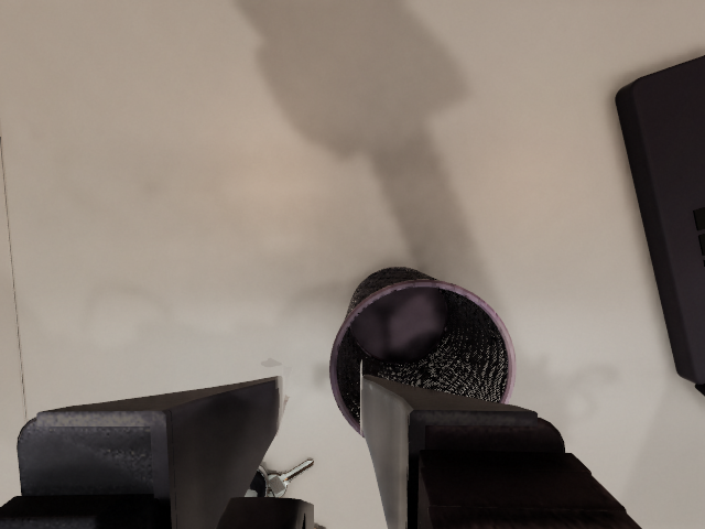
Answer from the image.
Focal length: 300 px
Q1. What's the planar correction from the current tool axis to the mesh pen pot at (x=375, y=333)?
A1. Shift 3.0 centimetres to the right and 1.1 centimetres down.

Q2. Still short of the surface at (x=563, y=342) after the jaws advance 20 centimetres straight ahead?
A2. no

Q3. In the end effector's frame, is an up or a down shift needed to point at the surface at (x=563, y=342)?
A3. For pointing at the surface at (x=563, y=342), the required vertical shift in gripper coordinates is down.

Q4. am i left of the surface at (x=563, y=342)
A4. yes

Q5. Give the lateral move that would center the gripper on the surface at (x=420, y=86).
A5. Roughly 6.3 centimetres to the right.

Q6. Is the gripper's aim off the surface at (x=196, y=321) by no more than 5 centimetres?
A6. no

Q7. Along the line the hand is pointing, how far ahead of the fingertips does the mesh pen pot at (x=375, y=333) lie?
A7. 11.3 centimetres ahead.

